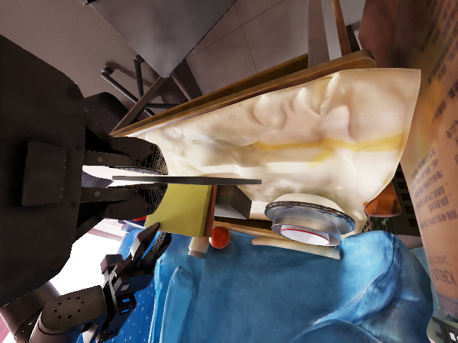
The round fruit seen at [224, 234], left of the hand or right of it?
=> Right
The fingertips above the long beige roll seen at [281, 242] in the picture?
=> Yes
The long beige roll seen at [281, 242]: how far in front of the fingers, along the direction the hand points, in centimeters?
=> 24.9 centimeters
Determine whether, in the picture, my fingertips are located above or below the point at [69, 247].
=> Above
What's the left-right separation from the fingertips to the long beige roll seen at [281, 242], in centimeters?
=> Right: 20.3 centimeters
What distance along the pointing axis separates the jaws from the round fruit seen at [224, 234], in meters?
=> 0.324 meters
